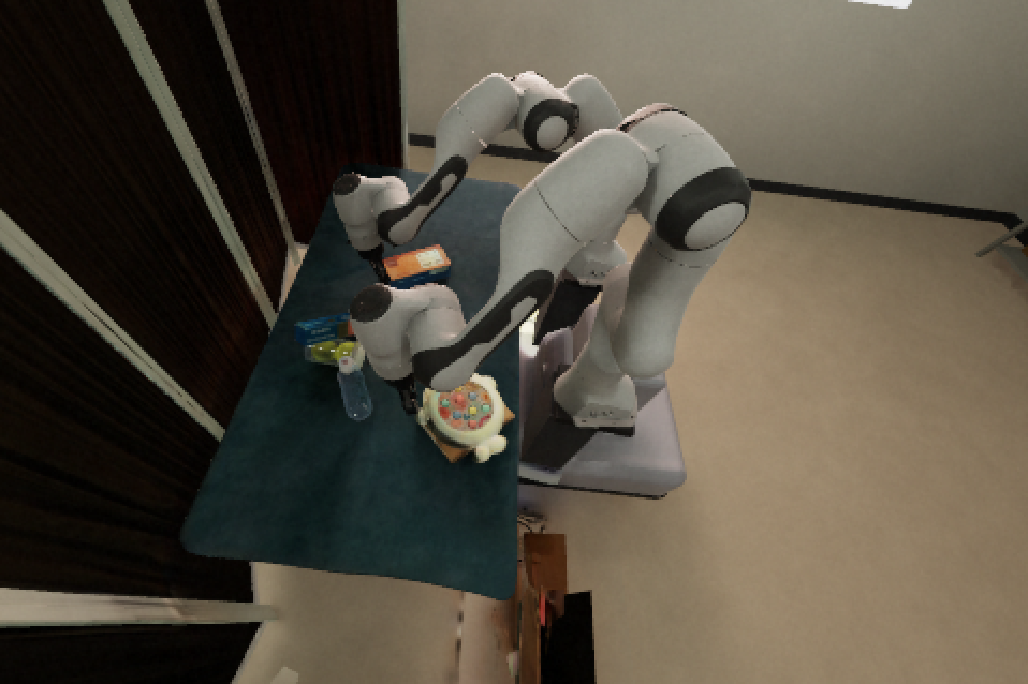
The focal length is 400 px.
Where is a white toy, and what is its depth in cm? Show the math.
Position in the image: (475, 429)
Endpoints: (431, 432), (503, 410)
Size in the image = sqrt((503 - 431)^2 + (432 - 410)^2) = 75 px
Actual size ≈ 18.5 cm
Distance from the camera = focal length * actual size / size in the image = 400 * 18.5 / 75 = 98.7 cm
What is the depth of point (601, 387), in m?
0.930
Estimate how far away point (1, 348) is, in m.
0.595
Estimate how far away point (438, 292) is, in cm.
64.5
